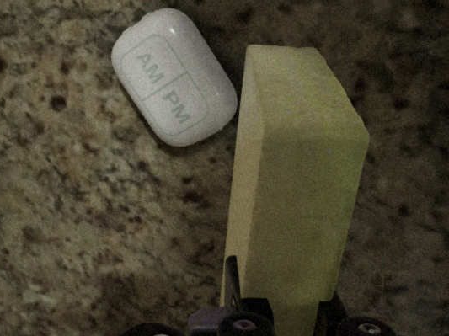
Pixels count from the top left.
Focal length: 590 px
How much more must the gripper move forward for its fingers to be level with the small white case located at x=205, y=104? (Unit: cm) 9.8
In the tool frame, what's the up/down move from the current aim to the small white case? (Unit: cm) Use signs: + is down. -4.0
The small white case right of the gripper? no
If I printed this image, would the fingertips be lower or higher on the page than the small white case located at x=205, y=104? lower
